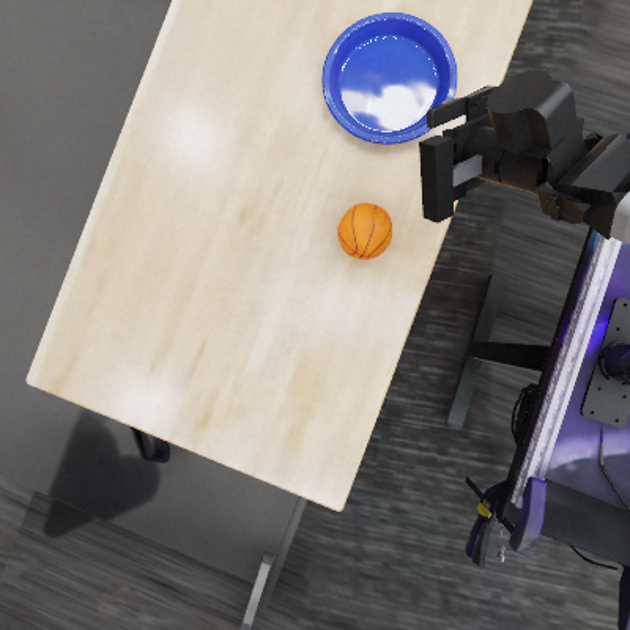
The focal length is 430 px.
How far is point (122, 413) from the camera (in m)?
0.732
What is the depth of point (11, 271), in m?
1.810
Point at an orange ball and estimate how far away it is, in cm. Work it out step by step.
Position in the image: (374, 226)
Endpoints: (364, 203), (364, 259)
Span in pixels = 259 − 203 = 56 px
True span ≈ 8.5 cm
Depth = focal length × true span / span in pixels = 430 × 8.5 / 56 = 65.3 cm
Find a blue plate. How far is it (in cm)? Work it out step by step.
Position in the image: (385, 92)
Endpoints: (348, 130), (428, 23)
Span in pixels = √((428 − 348)² + (130 − 23)²) = 134 px
True span ≈ 22.0 cm
Depth = focal length × true span / span in pixels = 430 × 22.0 / 134 = 70.6 cm
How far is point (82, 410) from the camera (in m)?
1.764
